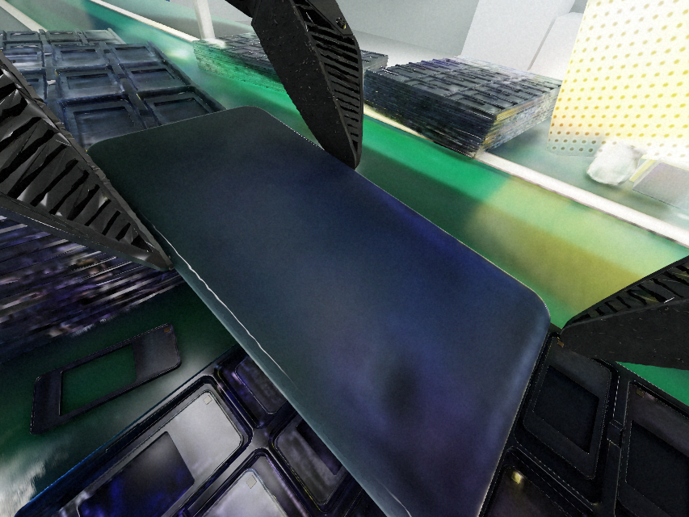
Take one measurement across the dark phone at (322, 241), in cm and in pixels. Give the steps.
Real size: about 15.5 cm
Edges: (212, 113), (502, 451)
Size in pixels = sqrt((502 - 212)^2 + (451 - 113)^2) = 445 px
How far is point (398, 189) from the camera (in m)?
0.487
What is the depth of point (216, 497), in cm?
16.7
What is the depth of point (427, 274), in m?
0.084
